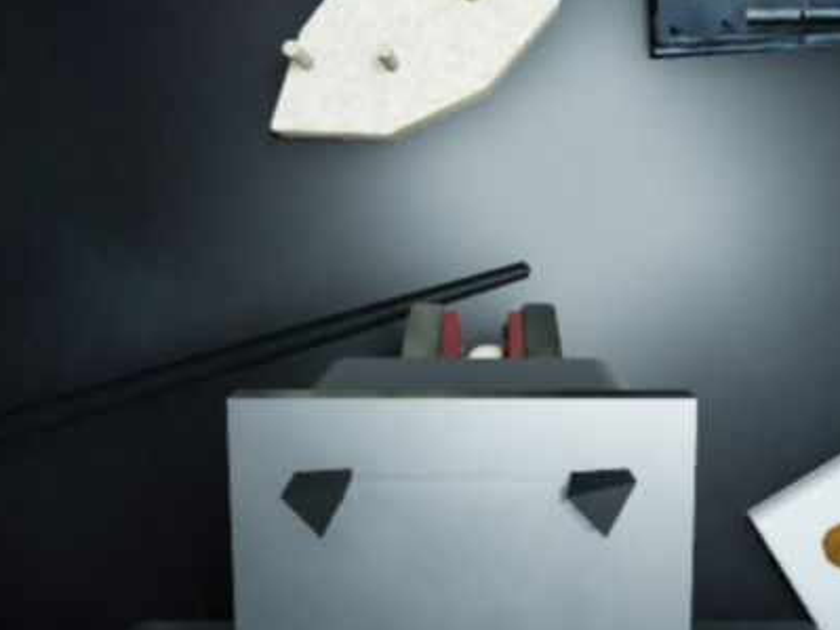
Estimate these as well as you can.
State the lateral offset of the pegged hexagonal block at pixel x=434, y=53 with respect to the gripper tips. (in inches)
left by 0.4 in
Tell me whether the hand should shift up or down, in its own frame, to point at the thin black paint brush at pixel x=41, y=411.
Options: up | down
down
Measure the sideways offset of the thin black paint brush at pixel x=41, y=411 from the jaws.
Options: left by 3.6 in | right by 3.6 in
left by 3.6 in
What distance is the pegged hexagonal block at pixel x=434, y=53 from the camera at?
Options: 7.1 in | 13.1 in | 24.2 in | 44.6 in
7.1 in
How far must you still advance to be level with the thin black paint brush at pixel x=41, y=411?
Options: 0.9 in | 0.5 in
0.9 in
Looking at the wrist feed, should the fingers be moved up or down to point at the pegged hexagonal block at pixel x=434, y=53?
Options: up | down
up
